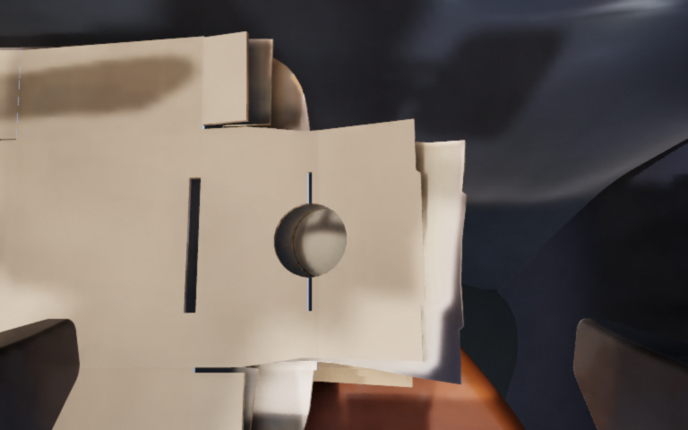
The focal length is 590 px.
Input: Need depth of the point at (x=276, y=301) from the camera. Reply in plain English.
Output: The depth of the point at (x=276, y=301) is 170 mm.
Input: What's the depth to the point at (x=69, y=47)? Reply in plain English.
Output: The distance between the lens and the point at (x=69, y=47) is 193 mm.
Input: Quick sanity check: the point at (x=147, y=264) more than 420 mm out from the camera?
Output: no
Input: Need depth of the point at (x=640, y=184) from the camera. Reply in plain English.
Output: From where the picture was taken, the point at (x=640, y=184) is about 500 mm away.
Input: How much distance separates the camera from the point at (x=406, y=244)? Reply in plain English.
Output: In camera coordinates, the point at (x=406, y=244) has a depth of 166 mm.
